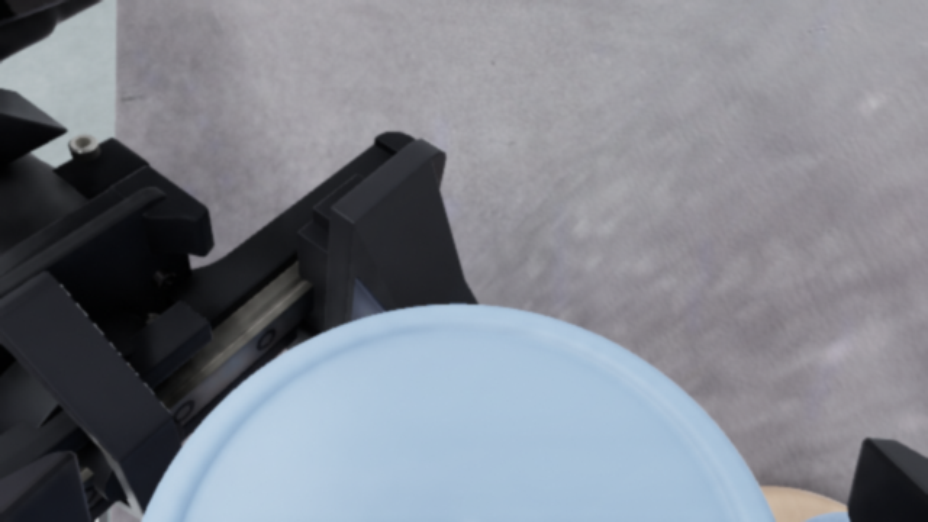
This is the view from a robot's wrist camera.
Can you confirm pixel (176,280) lies to the right of the end effector? Return a boolean.
Answer: false
Tell me whether pixel (123,186) is left or right of the end effector.
Answer: left
depth from camera for pixel (744,231)
[m]
Answer: 0.453
How far should the hand move laterally to line up with pixel (744,231)? [m] Use signs: + is right.
Answer: 0.170
In the camera's picture, would you move the gripper up or down to point at pixel (123,186)?
Answer: up
Robot, how far forward along the gripper's pointing direction is pixel (176,280) from your fingertips? [m]
Answer: 0.060
how far do the fingers have to go forward to get to pixel (123,186)
[m]
Answer: 0.054
